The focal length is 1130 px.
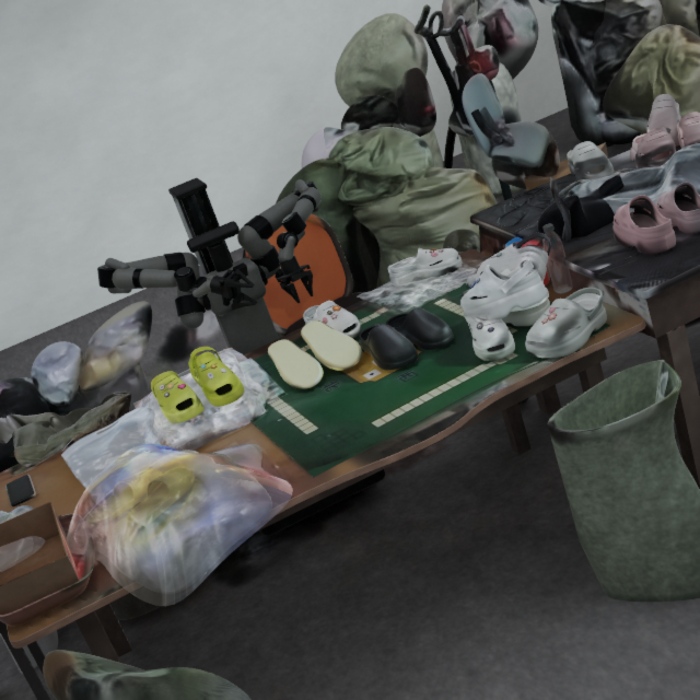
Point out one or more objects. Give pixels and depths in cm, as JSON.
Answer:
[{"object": "lime green clog", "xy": [167, 396], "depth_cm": 332.3}, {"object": "black phone", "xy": [15, 492], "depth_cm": 336.8}, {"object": "white clog", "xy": [411, 266], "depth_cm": 385.4}, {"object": "pale yellow slide", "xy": [290, 365], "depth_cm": 343.6}]

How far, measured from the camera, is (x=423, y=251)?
12.657ft

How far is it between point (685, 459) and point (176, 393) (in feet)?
4.988

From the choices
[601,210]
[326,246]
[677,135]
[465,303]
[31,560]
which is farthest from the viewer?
[326,246]

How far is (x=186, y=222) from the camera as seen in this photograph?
12.559ft

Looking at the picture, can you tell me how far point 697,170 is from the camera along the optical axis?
3.522 metres

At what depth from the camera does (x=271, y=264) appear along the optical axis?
151.28 inches

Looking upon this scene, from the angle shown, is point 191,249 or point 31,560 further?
point 191,249

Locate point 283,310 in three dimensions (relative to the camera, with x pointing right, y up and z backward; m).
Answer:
(-0.271, 0.164, -4.627)

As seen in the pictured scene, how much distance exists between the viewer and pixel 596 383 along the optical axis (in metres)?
3.226

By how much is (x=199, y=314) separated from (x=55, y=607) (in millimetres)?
1306

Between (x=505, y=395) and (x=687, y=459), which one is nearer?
(x=505, y=395)

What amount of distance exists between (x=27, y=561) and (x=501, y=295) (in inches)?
58.34

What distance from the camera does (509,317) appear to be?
3.326 m

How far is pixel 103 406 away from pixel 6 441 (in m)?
0.417

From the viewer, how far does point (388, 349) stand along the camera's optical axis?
3.305m

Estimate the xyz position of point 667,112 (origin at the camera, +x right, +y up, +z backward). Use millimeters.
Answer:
(1112, 833, -3949)

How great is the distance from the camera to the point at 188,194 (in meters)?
3.771
